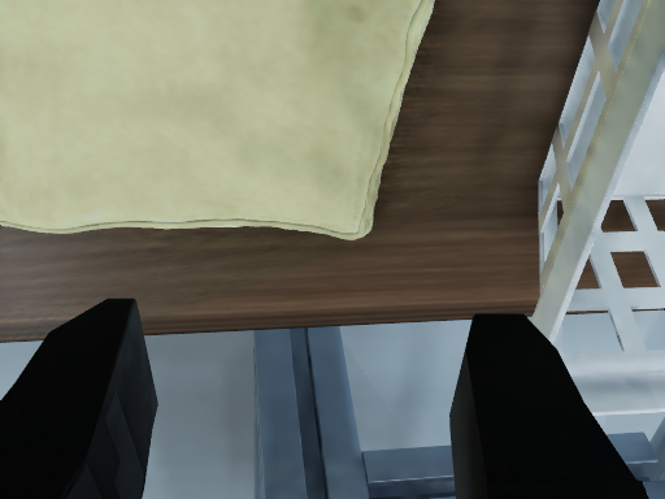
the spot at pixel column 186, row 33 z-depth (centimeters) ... 17
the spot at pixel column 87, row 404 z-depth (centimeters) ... 10
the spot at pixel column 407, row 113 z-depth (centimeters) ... 20
